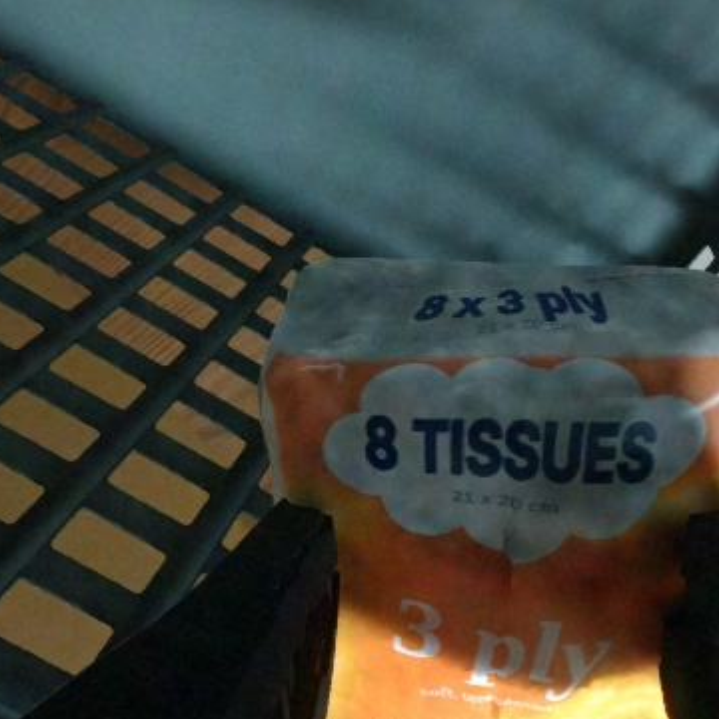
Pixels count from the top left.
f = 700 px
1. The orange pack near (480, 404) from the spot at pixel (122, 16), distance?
Around 0.308 metres
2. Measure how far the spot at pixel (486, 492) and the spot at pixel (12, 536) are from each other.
Around 0.149 metres
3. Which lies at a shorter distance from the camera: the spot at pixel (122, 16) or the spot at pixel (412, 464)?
The spot at pixel (412, 464)
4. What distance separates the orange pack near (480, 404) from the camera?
Around 0.069 metres
